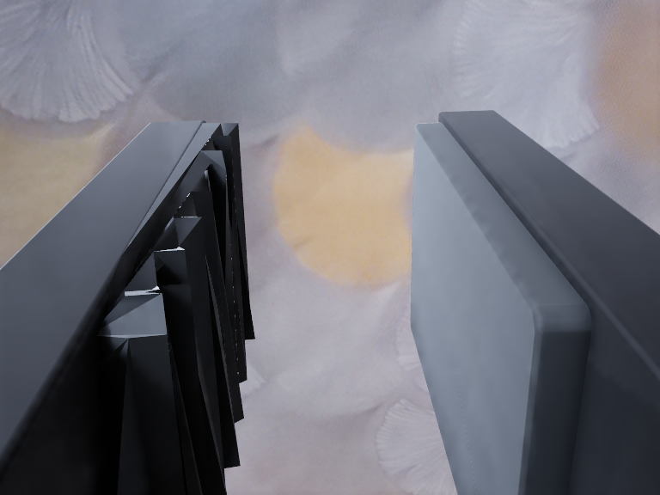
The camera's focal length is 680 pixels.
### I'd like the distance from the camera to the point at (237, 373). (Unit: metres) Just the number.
0.073

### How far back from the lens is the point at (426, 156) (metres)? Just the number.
0.071

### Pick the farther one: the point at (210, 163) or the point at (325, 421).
point at (325, 421)

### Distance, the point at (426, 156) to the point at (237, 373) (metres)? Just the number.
0.030

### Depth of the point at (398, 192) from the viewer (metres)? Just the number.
0.218

